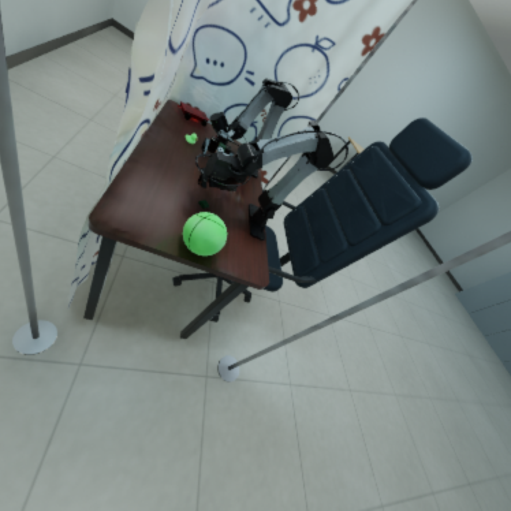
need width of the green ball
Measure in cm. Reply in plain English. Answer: It's about 12.6 cm across.
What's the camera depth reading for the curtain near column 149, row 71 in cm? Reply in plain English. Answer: 49.1 cm or so.
